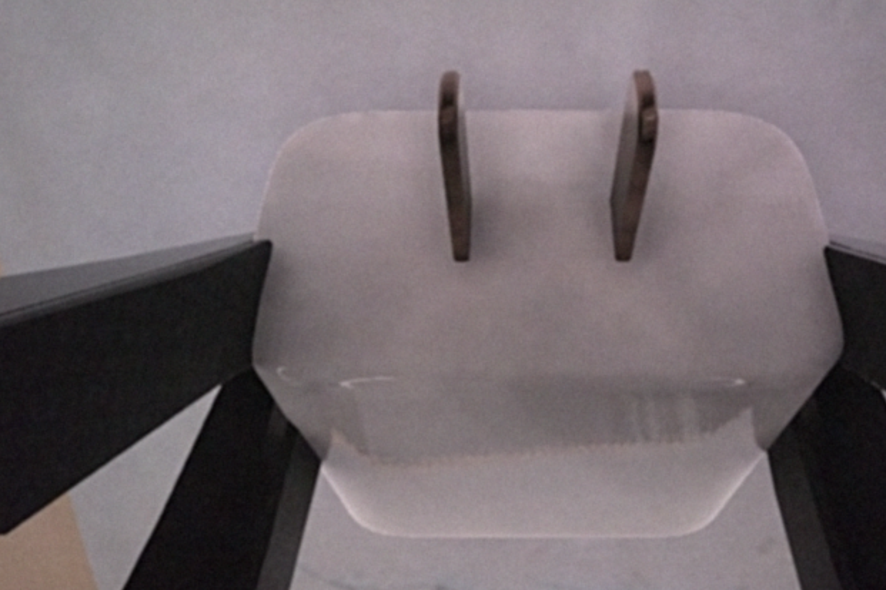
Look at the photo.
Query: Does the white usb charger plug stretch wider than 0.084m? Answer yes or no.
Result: No
